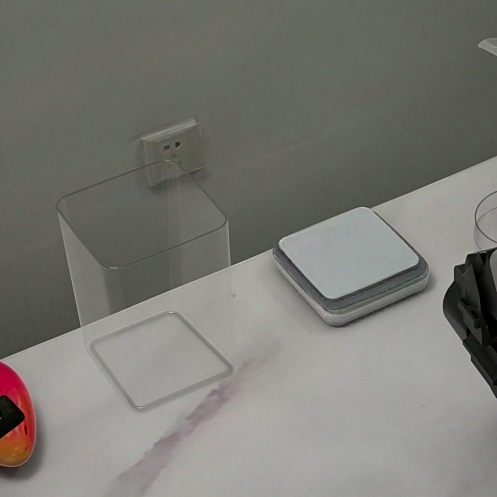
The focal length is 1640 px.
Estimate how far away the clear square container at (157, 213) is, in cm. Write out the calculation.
Real size ~ 20.4 cm
Opposite edges: (132, 169), (180, 397)
Size in the image = sqrt((180 - 132)**2 + (397 - 169)**2) = 233 px
Depth = focal length * real size / size in the image = 1640 * 20.4 / 233 = 143.6 cm
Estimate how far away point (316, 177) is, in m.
2.579
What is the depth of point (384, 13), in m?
2.463
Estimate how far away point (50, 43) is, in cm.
221.2
